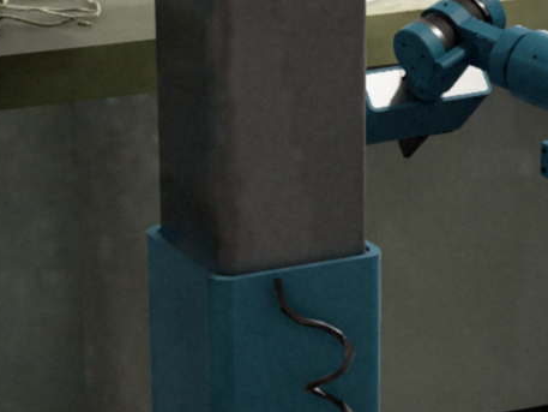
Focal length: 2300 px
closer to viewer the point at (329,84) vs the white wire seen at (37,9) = The point at (329,84).
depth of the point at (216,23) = 1.62 metres.
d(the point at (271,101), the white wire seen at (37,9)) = 0.98 metres.
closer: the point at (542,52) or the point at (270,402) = The point at (270,402).
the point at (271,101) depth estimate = 1.65 metres.
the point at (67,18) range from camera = 2.56 metres.
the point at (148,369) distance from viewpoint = 3.02 metres.
